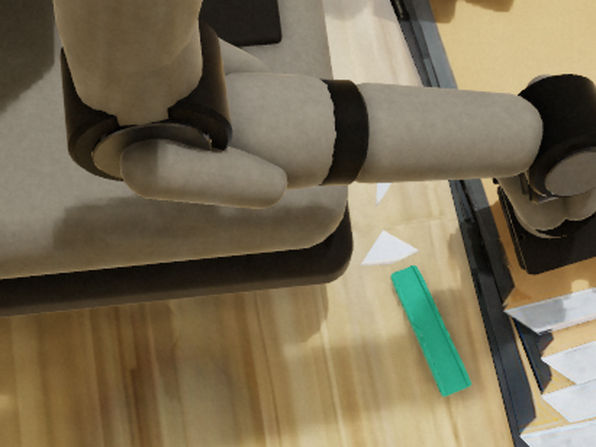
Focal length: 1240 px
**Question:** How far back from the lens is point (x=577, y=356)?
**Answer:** About 1.028 metres

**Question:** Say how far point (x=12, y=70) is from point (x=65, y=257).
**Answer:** About 0.137 metres

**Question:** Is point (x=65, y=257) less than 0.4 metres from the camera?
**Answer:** No

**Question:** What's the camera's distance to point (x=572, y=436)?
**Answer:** About 1.011 metres

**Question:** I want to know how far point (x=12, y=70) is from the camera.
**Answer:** About 0.873 metres

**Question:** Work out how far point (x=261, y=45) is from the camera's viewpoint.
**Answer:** About 0.888 metres

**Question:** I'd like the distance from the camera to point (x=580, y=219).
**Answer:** About 0.909 metres

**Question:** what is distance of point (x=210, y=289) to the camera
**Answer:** About 0.947 metres

